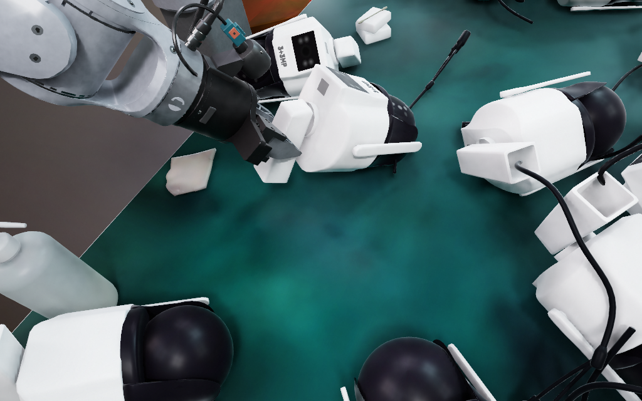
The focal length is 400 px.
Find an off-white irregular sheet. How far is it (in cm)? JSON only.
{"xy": [179, 178], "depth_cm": 61.0}
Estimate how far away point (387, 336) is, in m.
0.427
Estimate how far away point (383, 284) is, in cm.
46.3
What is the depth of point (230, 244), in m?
0.529
